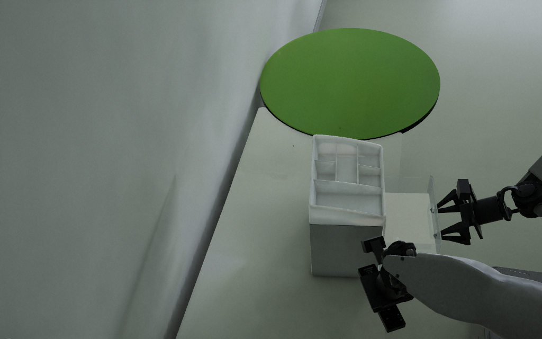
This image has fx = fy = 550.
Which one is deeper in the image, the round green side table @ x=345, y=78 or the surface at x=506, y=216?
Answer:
The round green side table @ x=345, y=78
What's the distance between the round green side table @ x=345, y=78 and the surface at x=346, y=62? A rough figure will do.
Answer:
0.1 meters
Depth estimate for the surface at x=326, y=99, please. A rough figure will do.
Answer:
1.8 meters
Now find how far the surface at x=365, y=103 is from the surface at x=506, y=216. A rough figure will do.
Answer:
0.7 meters
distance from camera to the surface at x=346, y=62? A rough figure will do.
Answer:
1.9 meters
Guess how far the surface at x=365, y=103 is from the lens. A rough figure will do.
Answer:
1.7 meters
